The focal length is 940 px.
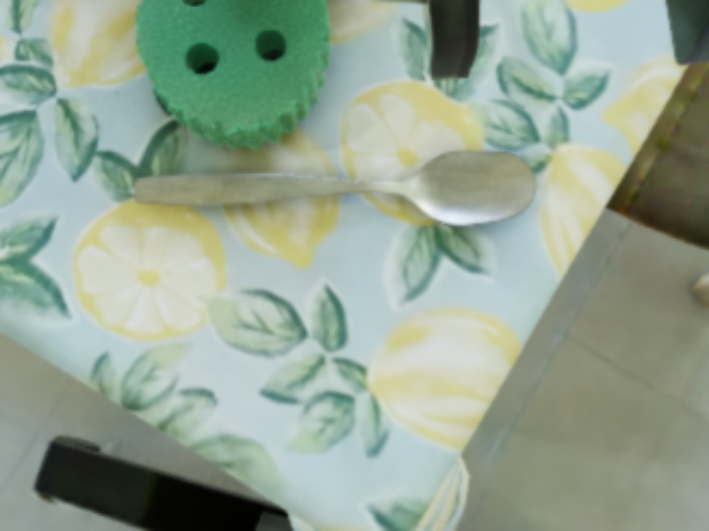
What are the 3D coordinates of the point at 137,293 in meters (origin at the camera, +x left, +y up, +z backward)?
(0.111, -0.014, -0.484)

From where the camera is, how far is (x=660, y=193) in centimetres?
80.6

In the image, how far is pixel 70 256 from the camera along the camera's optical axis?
484mm

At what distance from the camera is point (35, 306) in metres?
0.481

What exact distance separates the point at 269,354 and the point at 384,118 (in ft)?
0.450

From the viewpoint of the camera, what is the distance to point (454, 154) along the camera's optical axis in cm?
48.5

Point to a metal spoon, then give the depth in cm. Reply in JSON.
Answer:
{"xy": [443, 200], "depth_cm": 49.0}

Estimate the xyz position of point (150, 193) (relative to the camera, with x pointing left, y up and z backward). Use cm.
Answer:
(10.6, 3.7, -48.5)

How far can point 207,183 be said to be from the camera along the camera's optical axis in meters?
0.483

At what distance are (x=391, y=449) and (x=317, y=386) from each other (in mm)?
49

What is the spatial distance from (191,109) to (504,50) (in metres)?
0.169

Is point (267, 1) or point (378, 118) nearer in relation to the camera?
point (267, 1)

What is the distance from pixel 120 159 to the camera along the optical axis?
488 mm

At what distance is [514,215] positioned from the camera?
0.474 metres

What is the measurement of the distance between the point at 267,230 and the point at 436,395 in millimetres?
121

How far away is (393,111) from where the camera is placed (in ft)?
1.622

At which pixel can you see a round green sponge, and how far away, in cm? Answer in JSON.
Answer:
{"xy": [178, 40], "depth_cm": 45.6}
